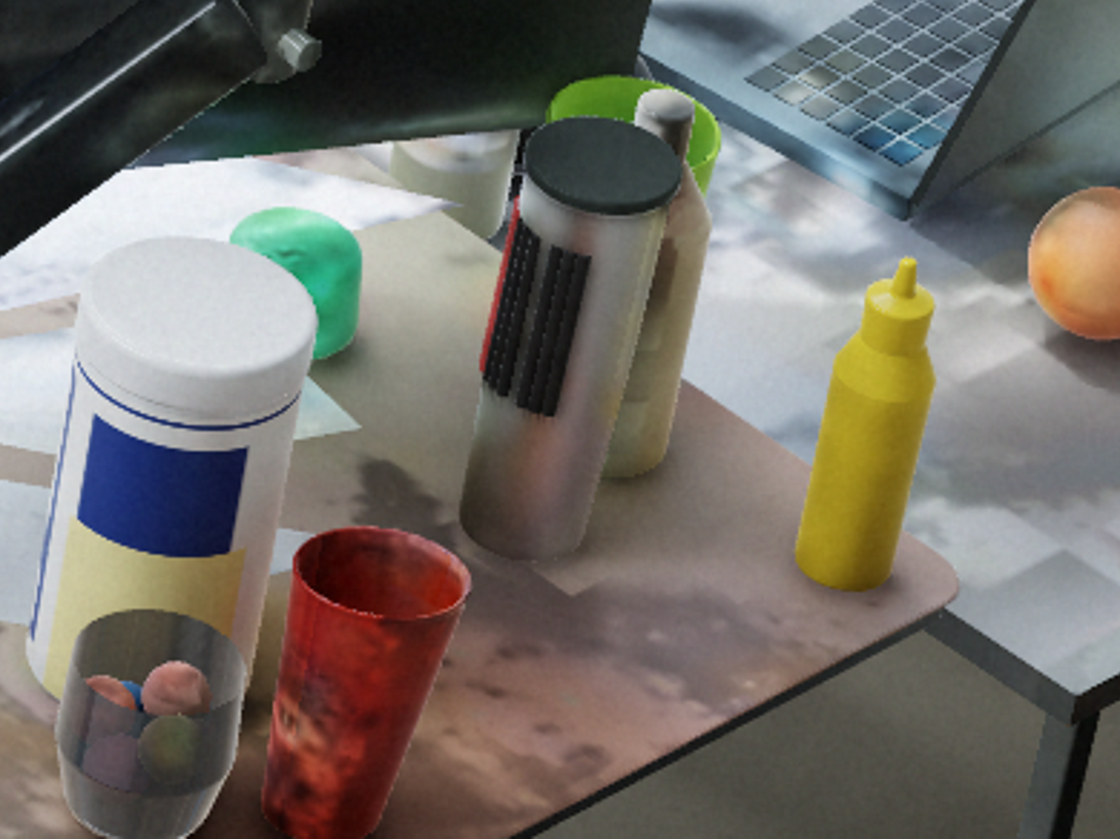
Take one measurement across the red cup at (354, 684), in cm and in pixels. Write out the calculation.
Real span ≈ 7.0 cm
Endpoints: (278, 674), (430, 695)
Span in the image = √((430 − 278)² + (695 − 674)²) = 153 px
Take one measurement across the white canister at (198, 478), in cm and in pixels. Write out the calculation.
Real span ≈ 10.5 cm
Endpoints: (57, 457), (283, 492)
Span in the image = √((283 − 57)² + (492 − 457)²) = 229 px
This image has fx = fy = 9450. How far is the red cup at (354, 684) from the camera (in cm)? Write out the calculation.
Distance = focal length × real span / span in the image = 9450 × 7.0 / 153 = 432.4 cm
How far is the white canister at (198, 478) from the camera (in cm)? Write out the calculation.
Distance = focal length × real span / span in the image = 9450 × 10.5 / 229 = 433.3 cm
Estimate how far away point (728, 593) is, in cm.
456.6
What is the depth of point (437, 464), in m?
4.624
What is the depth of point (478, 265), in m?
4.774
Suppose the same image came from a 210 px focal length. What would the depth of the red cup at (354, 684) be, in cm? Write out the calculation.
Distance = focal length × real span / span in the image = 210 × 7.0 / 153 = 9.6 cm
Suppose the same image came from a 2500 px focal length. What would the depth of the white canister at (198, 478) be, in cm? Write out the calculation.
Distance = focal length × real span / span in the image = 2500 × 10.5 / 229 = 114.6 cm
